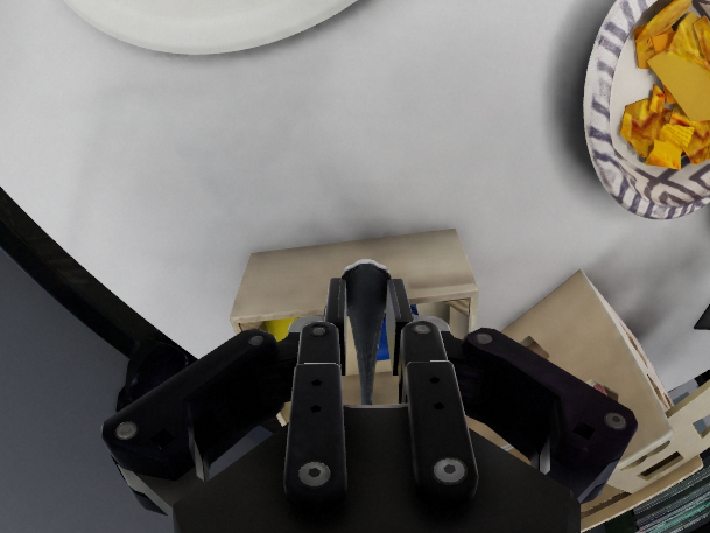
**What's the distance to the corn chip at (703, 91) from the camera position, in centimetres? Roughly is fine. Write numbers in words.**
seventeen centimetres

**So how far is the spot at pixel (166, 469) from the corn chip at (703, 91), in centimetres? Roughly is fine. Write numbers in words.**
thirty-one centimetres

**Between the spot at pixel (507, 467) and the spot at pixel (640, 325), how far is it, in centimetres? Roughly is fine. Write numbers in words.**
thirty-three centimetres

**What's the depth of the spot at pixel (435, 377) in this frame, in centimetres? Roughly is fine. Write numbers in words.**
nine centimetres

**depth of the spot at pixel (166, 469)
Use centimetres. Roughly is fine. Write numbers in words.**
seven centimetres

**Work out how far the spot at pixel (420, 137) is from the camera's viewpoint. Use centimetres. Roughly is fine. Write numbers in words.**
twenty-one centimetres

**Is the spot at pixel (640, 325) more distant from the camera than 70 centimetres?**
no

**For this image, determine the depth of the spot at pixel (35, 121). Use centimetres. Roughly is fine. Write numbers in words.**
twenty centimetres

